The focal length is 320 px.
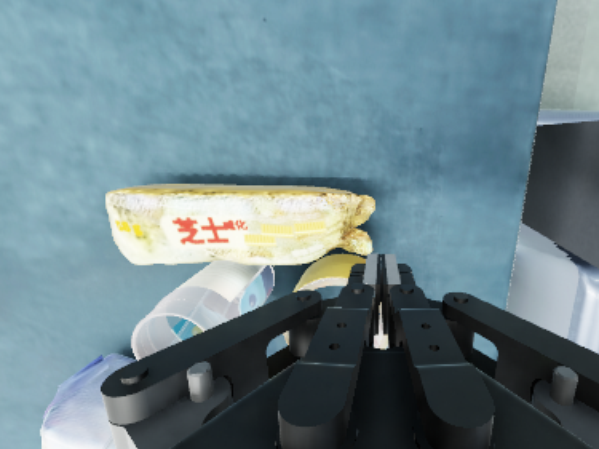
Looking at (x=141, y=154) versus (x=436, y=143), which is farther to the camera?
(x=141, y=154)

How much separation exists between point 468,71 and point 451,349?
9.63 inches

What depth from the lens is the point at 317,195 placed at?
242 mm

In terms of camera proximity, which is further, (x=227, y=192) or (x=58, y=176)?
(x=58, y=176)

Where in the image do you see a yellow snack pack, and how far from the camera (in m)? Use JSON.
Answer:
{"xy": [235, 218], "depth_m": 0.255}

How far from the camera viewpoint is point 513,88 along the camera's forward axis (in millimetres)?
222

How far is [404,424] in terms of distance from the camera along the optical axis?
0.058m

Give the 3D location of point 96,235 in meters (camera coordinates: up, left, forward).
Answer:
(-0.010, 0.170, 0.353)

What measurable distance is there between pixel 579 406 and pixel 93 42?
0.374 meters

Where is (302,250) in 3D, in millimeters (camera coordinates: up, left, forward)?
(-19, -9, 255)

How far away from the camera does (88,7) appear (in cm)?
29.7

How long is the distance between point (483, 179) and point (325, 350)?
24.1cm

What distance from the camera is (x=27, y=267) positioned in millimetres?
380

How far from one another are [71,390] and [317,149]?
0.939 feet

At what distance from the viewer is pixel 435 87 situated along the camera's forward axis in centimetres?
23.9

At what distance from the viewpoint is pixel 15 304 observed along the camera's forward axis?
39.6 centimetres

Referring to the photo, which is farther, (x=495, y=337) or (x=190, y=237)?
(x=190, y=237)

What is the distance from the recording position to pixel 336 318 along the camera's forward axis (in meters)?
0.087
